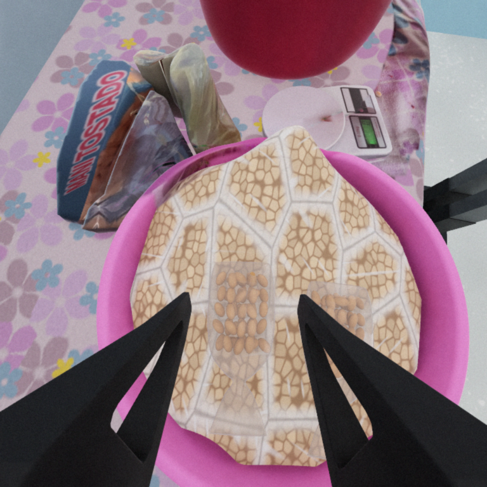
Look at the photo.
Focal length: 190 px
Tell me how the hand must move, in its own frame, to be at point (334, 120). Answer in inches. 5.9 inches to the right, 4.3 inches up, 12.2 inches forward.
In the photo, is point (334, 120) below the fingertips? No.
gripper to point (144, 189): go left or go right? Left.
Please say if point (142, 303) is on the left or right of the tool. Left.
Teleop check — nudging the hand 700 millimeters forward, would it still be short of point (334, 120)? No.
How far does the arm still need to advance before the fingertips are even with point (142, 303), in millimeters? 59 millimeters.
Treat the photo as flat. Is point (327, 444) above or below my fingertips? Below.
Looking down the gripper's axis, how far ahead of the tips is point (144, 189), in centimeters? 20.6 centimeters.
